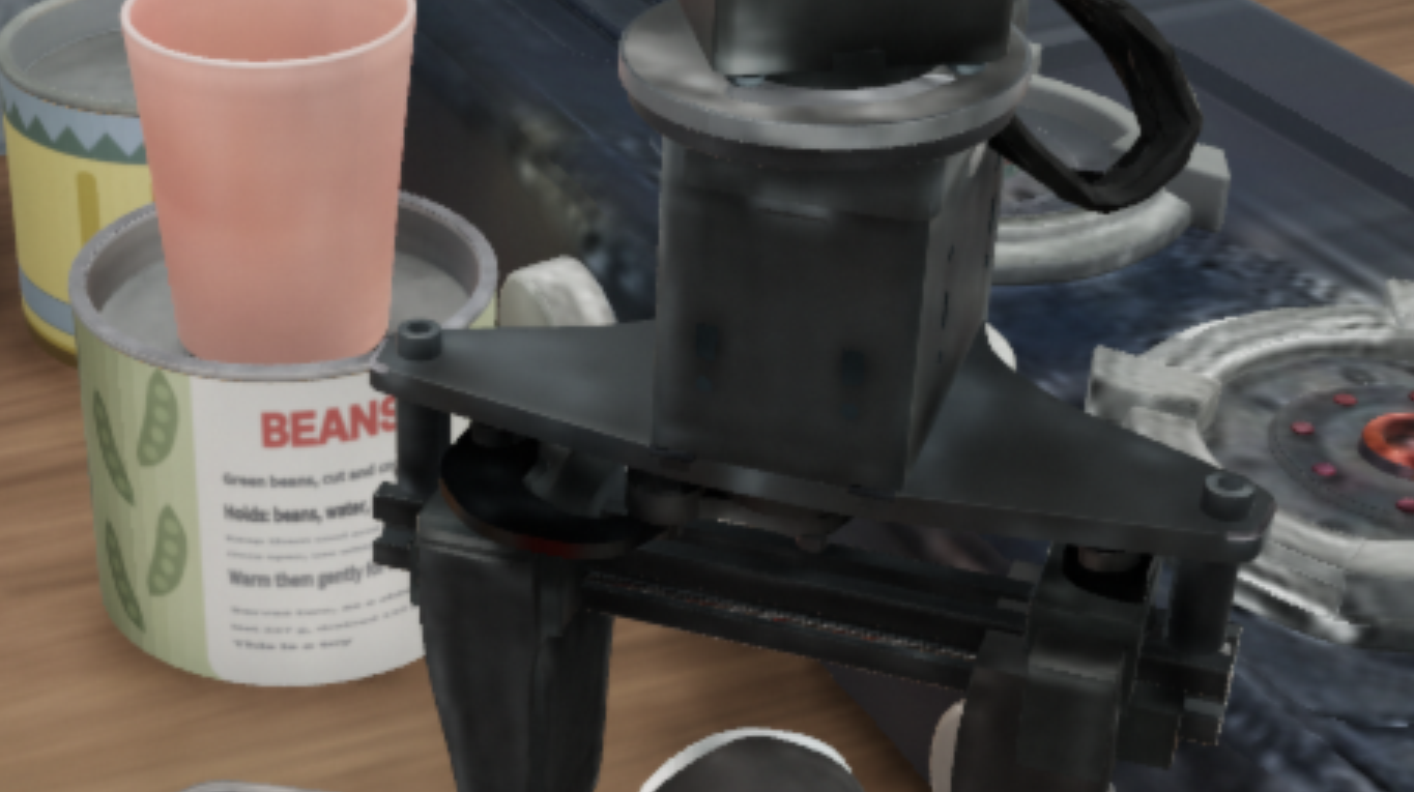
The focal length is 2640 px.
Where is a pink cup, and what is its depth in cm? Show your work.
Position in the image: (287, 132)
Opposite edges: (146, 159), (400, 159)
Apparent span = 400 − 146 = 254 px
Physical span ≈ 3.7 cm
Depth = focal length × physical span / apparent span = 2640 × 3.7 / 254 = 38.5 cm
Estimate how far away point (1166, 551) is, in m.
0.273
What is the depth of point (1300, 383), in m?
0.384
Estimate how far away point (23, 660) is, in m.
0.410
